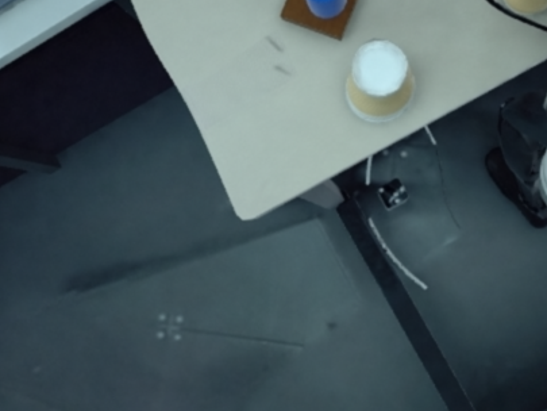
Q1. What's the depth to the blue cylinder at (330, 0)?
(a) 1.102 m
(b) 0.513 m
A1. b

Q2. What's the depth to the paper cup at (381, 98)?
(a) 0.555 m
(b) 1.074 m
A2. a

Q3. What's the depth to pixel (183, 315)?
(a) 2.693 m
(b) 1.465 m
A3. b

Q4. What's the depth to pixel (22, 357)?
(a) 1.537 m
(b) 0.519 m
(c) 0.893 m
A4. a

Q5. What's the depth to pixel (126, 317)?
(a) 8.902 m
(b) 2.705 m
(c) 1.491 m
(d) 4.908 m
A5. c

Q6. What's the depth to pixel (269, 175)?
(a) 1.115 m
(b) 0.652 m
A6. b

